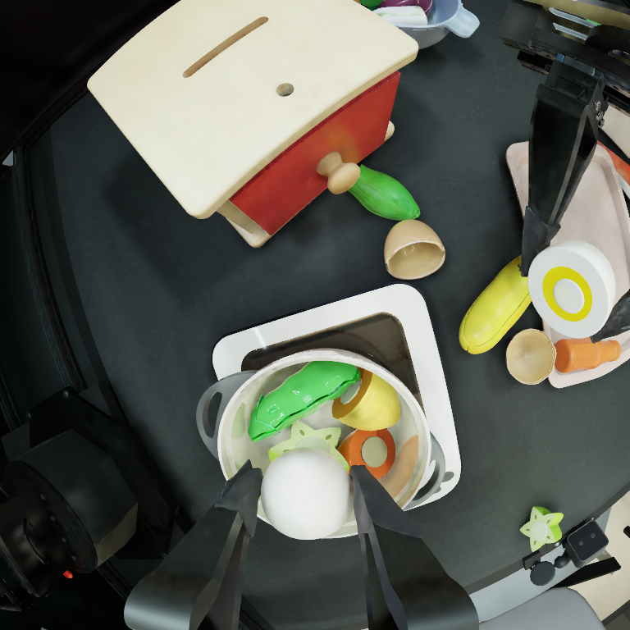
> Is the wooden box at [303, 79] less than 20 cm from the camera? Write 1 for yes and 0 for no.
1
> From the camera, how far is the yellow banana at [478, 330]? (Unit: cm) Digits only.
19.9
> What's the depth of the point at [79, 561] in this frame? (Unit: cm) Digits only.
16.9
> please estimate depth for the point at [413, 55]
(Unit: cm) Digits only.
12.2
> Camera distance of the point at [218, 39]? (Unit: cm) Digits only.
12.6
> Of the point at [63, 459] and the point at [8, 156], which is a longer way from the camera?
point at [8, 156]
